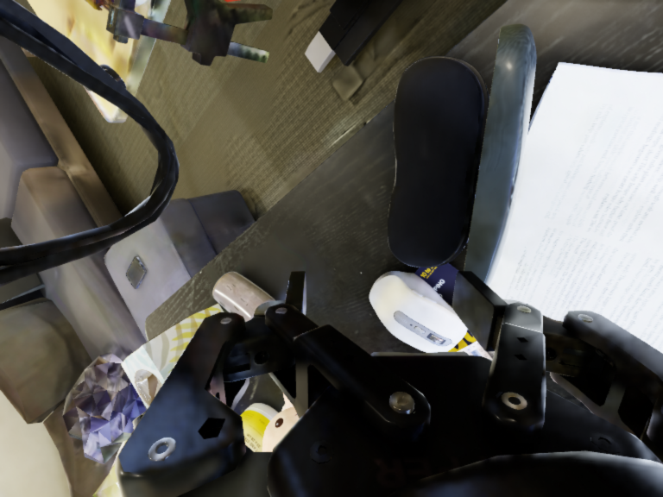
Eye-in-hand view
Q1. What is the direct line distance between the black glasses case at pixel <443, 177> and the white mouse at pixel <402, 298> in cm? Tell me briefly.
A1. approx 12.1 cm

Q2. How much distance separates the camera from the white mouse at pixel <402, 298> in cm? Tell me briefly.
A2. 30.7 cm, roughly.

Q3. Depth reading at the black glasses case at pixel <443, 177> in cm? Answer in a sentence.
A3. I'd say 24.2 cm.

